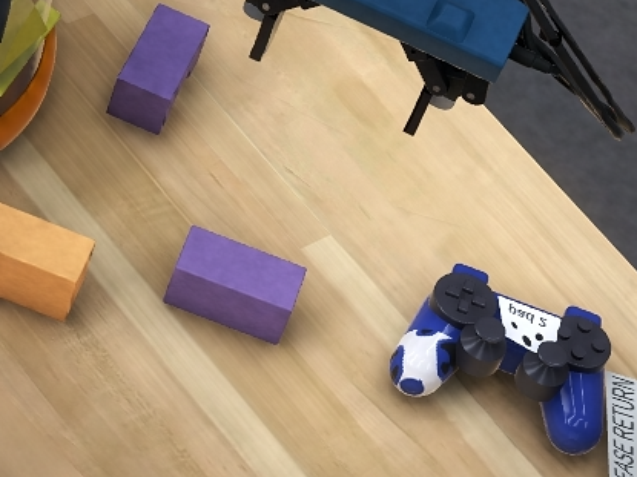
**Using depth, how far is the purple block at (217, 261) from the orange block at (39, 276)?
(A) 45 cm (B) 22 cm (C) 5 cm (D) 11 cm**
D

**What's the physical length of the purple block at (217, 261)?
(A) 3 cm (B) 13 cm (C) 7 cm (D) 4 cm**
C

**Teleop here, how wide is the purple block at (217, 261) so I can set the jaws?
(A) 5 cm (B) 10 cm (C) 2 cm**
A

